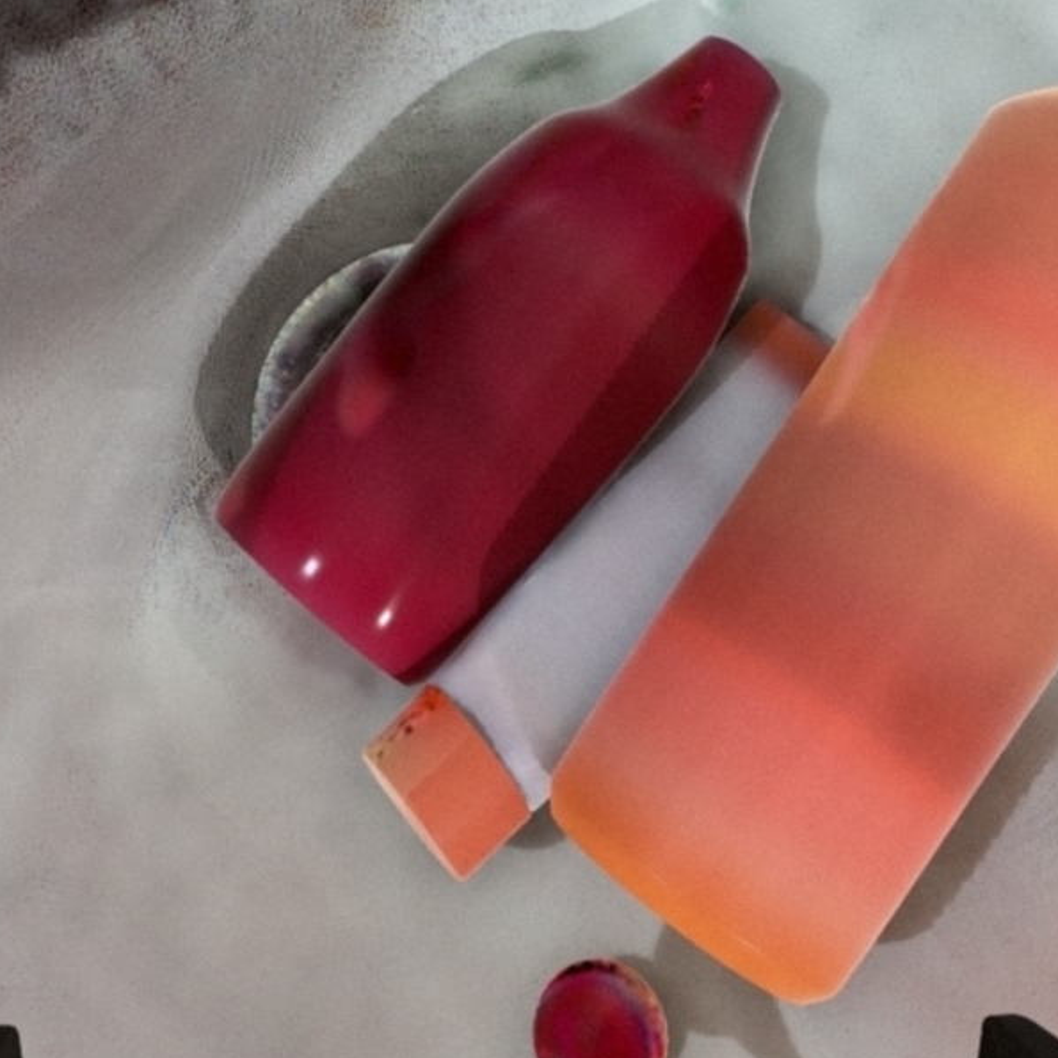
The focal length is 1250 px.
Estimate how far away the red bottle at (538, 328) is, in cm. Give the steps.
Real size ≈ 17.8 cm
Edge pixels: (306, 608), (760, 63)
Apparent size = √((760 − 306)² + (608 − 63)²) = 709 px
Distance from the camera = focal length × real size ÷ apparent size = 1250 × 17.8 ÷ 709 = 31.4 cm
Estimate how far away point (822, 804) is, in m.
0.230
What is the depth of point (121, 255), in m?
0.324
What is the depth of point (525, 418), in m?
0.297
